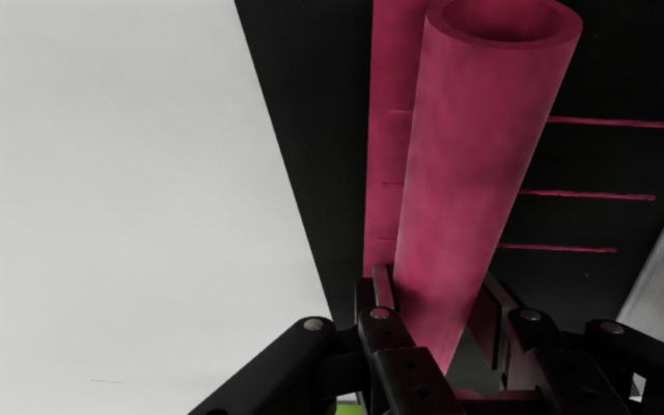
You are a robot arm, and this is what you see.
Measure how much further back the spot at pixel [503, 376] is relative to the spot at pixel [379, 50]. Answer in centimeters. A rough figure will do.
2 cm

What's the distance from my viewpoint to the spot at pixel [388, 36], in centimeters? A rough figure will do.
10 cm

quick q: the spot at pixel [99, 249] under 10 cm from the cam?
no

